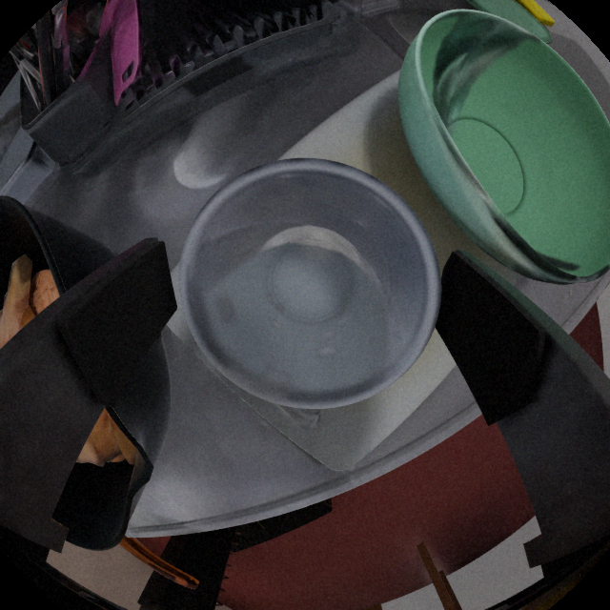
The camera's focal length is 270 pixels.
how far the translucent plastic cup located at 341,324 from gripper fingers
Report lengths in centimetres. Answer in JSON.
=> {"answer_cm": 6.7}
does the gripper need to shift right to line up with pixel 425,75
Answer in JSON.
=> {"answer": true}
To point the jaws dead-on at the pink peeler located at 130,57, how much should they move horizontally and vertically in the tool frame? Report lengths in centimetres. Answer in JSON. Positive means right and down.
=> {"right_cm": -11.4, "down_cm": -12.0}
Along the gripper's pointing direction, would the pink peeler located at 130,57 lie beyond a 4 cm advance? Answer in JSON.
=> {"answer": true}
